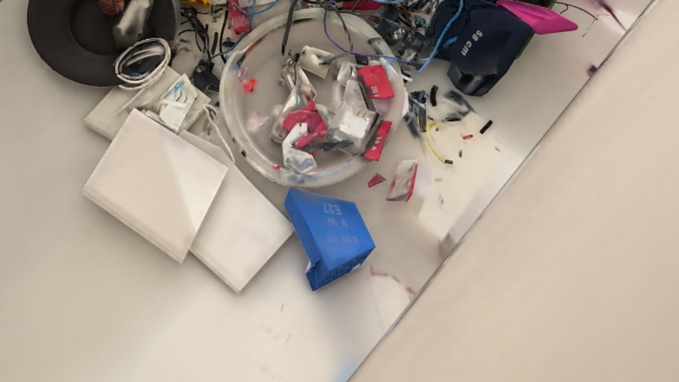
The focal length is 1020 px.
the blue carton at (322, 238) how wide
0.1 meters
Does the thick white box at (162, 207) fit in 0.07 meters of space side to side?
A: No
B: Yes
A: No
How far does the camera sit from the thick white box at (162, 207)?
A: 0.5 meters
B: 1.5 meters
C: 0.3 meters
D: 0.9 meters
B: 1.5 meters
